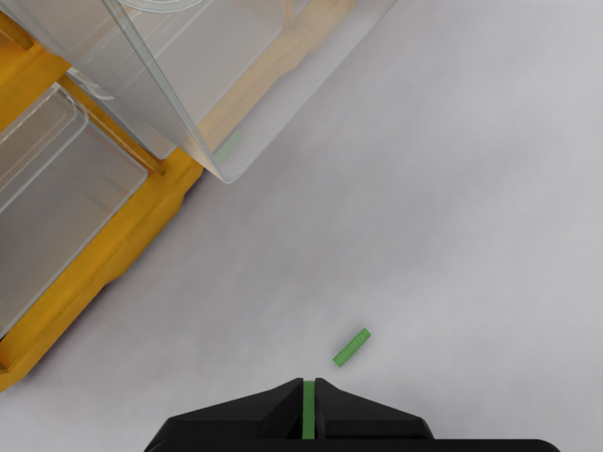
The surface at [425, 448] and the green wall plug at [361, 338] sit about 5.4 in from each other.
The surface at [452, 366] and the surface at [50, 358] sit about 8.7 in from each other.
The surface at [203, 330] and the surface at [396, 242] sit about 4.8 in from each other.
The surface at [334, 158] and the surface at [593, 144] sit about 6.6 in from each other.
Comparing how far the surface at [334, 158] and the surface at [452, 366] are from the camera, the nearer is the surface at [452, 366].
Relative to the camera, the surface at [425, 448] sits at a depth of 2.2 in.
